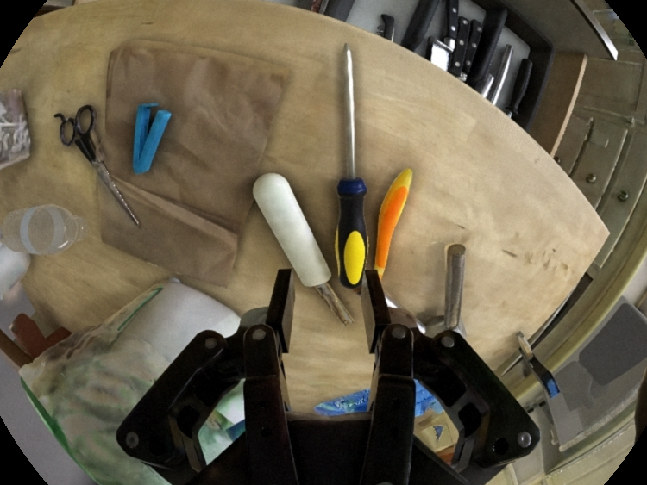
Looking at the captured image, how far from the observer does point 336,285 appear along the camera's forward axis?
0.833 feet

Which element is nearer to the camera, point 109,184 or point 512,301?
point 109,184

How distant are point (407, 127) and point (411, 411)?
0.183m

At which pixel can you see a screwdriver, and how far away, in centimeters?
(354, 195), 17.8 centimeters

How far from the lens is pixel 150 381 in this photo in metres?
0.120

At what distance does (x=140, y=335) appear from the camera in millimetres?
156

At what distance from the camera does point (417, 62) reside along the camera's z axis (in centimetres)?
14.6

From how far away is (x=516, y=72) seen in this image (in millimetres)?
273

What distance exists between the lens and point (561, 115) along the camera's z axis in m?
0.236

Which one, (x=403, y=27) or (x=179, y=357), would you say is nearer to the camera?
(x=179, y=357)

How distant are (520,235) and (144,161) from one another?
0.377 m

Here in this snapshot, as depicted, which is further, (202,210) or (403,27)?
(403,27)

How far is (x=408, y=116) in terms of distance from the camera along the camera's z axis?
0.555 feet

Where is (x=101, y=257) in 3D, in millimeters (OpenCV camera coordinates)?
(-278, 18, 233)

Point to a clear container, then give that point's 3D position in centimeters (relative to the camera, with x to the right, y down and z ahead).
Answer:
(38, 233), at (-30.7, -0.9, 14.8)

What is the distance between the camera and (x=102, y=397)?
0.289 ft

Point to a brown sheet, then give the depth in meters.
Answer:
[204,177], 0.189 meters

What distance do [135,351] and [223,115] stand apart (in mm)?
186

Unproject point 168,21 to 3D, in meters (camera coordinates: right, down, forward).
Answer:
(-0.121, -0.173, 0.118)

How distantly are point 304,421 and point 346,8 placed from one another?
0.395m
